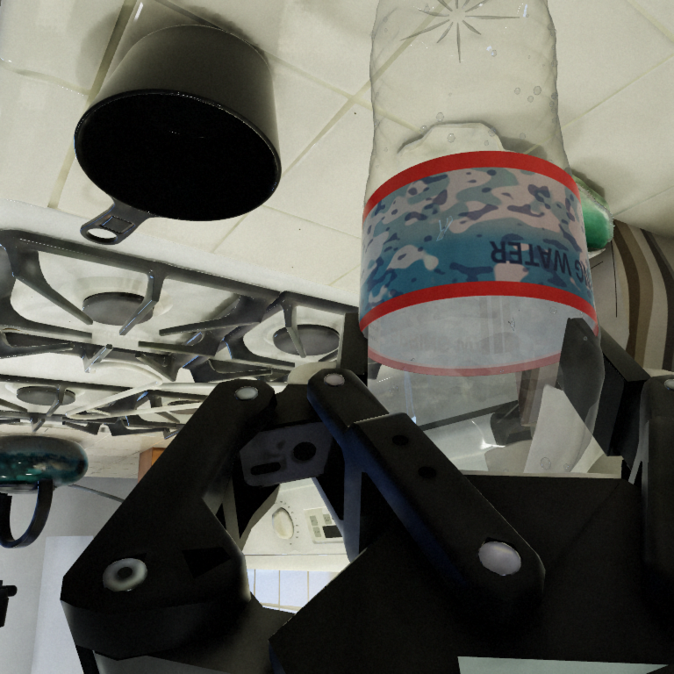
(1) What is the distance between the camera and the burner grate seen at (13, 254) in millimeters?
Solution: 405 millimetres
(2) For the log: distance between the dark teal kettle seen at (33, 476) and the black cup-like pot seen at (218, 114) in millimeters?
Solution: 982 millimetres
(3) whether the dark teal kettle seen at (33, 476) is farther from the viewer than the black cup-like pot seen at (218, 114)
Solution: Yes
